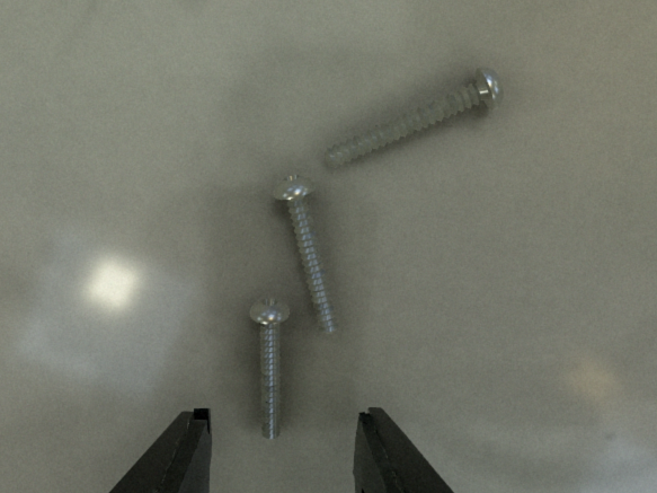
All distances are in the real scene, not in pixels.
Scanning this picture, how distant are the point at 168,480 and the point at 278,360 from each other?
0.135 feet

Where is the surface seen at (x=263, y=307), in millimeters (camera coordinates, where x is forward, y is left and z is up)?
(104, 13, -12)

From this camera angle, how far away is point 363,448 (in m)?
0.087

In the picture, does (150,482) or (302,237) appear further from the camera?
(302,237)

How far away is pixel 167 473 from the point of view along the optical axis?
7.3 cm

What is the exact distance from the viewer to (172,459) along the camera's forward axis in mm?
77

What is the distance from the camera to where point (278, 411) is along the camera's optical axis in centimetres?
11.5

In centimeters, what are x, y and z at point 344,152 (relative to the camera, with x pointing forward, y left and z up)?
(9.7, -0.3, 1.7)

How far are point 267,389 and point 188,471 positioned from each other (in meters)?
0.037

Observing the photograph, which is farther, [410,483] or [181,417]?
[181,417]

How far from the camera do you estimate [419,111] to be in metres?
0.096

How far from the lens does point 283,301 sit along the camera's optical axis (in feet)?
0.350

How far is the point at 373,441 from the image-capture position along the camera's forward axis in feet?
0.272

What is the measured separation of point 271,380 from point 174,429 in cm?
2.7

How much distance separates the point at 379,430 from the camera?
0.287 ft

